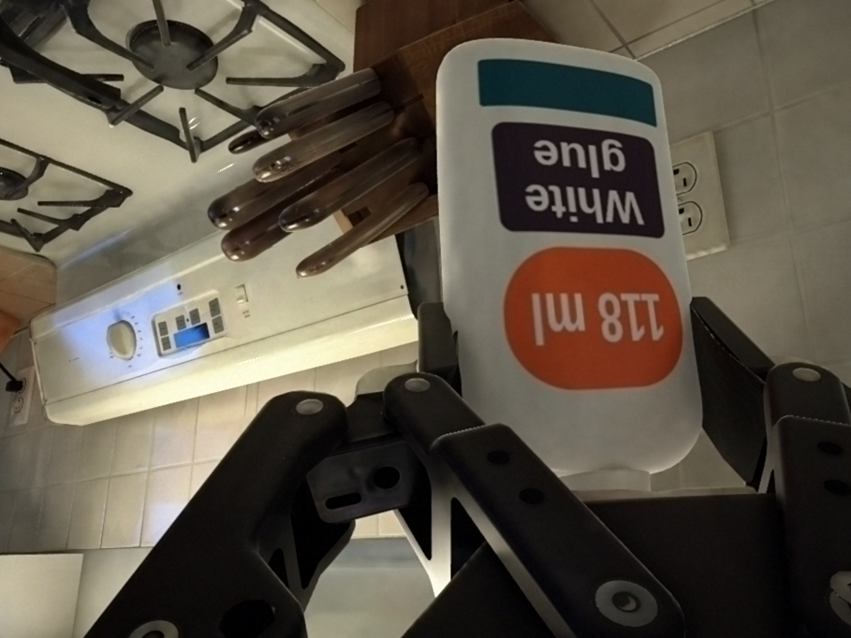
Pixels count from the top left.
Relative to the jaws, the side-to-side position of the knife @ [296, 155] is 10 cm to the left.
Only counting the approach direction, the knife @ [296, 155] is forward of the fingertip plane by 25 cm.
